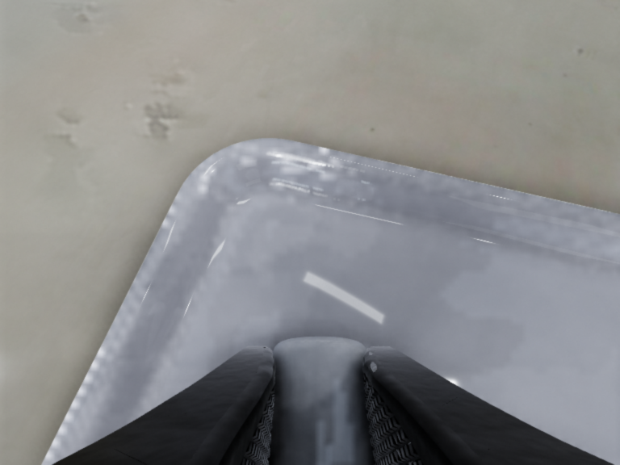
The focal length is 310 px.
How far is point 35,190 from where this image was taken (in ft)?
0.345

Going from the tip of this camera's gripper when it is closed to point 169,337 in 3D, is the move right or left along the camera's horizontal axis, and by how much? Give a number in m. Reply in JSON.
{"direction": "left", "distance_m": 0.040}

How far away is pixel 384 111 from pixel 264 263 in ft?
0.253

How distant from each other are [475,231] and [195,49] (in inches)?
5.26

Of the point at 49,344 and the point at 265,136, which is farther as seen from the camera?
the point at 265,136

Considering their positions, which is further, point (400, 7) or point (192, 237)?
point (400, 7)

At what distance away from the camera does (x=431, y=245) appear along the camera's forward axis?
0.309 ft

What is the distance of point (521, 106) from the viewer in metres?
0.122

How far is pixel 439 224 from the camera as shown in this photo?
96 mm

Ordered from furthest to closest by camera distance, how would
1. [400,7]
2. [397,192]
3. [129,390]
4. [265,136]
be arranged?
[400,7], [265,136], [397,192], [129,390]

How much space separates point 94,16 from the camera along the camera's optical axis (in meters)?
0.141

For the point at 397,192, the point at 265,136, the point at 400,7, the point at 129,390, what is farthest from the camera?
the point at 400,7

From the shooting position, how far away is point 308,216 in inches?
3.84

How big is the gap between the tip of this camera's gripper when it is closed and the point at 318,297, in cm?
2.7

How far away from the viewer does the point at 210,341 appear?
0.083 metres

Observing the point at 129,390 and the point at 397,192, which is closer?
the point at 129,390

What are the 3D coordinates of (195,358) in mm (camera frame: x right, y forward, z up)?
(-30, 81, -33)

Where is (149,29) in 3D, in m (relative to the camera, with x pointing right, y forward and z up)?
(-0.072, 0.138, 0.091)

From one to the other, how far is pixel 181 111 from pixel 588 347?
15.3cm

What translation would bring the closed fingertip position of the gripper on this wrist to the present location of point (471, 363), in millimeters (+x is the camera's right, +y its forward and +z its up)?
(41, 17, -2)

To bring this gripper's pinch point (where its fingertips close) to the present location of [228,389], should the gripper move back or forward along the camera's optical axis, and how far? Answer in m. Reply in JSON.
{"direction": "back", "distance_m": 0.025}

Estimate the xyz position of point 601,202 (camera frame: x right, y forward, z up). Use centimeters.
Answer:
(10.0, 10.5, 1.0)

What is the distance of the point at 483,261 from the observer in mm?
92

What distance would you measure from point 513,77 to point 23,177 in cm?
19.2

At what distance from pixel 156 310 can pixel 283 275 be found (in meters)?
0.035

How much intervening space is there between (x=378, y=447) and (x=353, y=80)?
125 millimetres

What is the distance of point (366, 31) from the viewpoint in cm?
13.8
